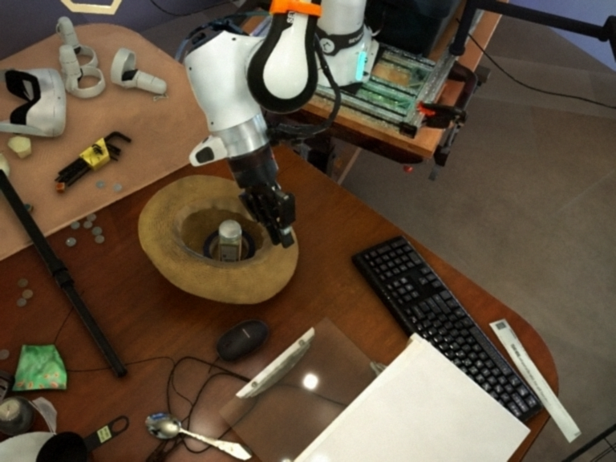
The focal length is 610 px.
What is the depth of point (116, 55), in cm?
148.5
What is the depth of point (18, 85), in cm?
147.1
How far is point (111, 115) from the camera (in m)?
1.51
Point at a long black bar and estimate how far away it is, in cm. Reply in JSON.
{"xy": [49, 255], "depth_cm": 122.2}
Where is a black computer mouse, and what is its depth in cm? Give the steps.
Location: (239, 341)
Endpoints: (227, 331), (242, 358)
Size in pixels = √((242 - 227)² + (358 - 331)²) = 31 px
Real size ≈ 5.8 cm
Distance from the camera = focal length × real size / size in pixels = 610 × 5.8 / 31 = 114.1 cm
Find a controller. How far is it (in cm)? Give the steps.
Location: (120, 75)
Endpoints: (113, 62), (166, 86)
Size in pixels = √((166 - 113)² + (86 - 62)²) = 58 px
Real size ≈ 13.8 cm
Distance from the camera = focal length × real size / size in pixels = 610 × 13.8 / 58 = 145.1 cm
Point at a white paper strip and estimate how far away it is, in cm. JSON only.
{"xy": [527, 370], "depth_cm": 118.5}
